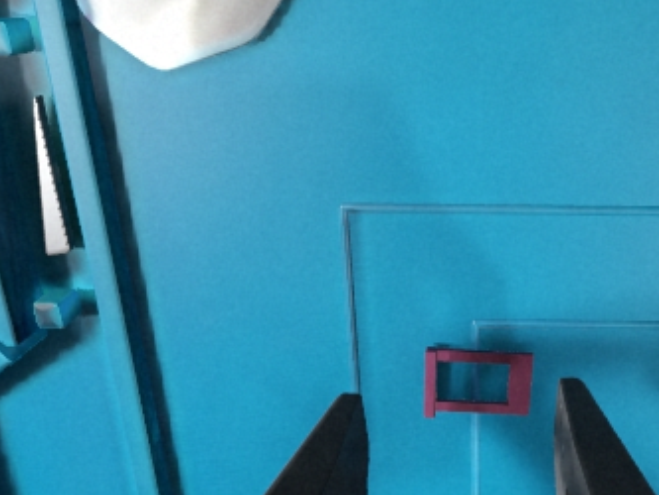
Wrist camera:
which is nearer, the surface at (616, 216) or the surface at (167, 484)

surface at (616, 216)

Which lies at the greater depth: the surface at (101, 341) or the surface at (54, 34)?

surface at (101, 341)

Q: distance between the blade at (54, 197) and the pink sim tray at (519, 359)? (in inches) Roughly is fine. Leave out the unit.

3

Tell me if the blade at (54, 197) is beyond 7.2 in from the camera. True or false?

false

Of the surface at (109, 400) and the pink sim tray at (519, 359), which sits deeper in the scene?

surface at (109, 400)

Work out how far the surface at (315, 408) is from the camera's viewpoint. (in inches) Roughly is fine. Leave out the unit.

5

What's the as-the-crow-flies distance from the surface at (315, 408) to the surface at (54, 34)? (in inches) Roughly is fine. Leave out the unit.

3

